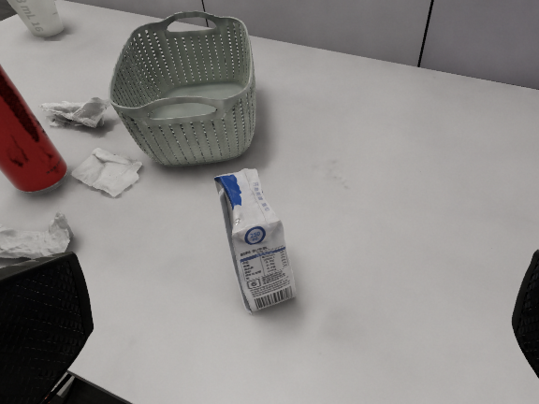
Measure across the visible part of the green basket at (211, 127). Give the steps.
Physical span ≈ 15.7 cm
Edge pixels: (108, 95), (255, 82)
Apparent span = √((255 − 108)² + (95 − 82)²) = 148 px
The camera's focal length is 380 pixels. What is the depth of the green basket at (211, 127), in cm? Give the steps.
Distance = focal length × physical span / apparent span = 380 × 15.7 / 148 = 40.3 cm
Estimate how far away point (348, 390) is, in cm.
29.2
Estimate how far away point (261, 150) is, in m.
0.483
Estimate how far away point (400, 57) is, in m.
0.624
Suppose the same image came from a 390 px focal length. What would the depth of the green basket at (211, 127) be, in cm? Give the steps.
Distance = focal length × physical span / apparent span = 390 × 15.7 / 148 = 41.4 cm
